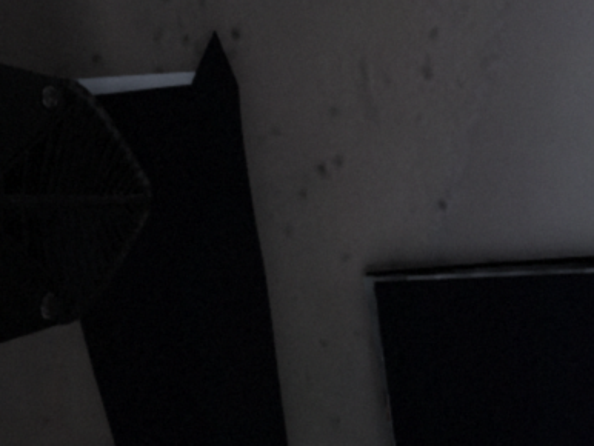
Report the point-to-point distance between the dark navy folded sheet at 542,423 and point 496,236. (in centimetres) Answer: 5.7
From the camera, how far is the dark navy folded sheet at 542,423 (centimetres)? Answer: 22.3
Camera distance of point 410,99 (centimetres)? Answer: 19.7
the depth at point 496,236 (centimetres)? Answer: 20.9
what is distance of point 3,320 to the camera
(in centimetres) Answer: 14.1
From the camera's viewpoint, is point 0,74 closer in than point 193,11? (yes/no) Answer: yes
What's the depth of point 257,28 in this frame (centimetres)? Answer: 19.7
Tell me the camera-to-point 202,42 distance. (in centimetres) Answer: 20.1
